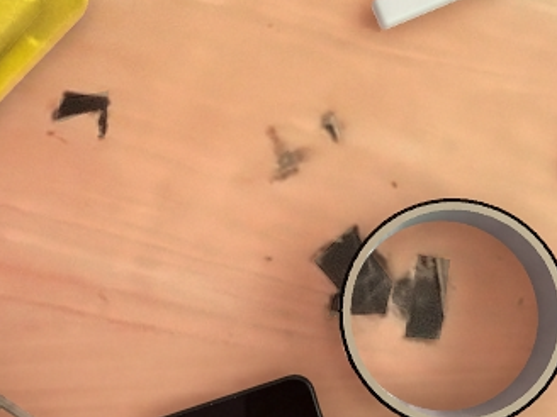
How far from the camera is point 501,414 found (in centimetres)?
27.1

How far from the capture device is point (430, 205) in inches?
11.21

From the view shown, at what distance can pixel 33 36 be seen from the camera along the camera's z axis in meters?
0.329

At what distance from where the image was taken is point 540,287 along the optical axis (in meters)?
0.296

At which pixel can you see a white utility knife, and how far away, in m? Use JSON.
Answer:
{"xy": [405, 0], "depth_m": 0.322}

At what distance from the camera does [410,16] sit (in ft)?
1.057

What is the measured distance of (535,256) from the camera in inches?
11.24
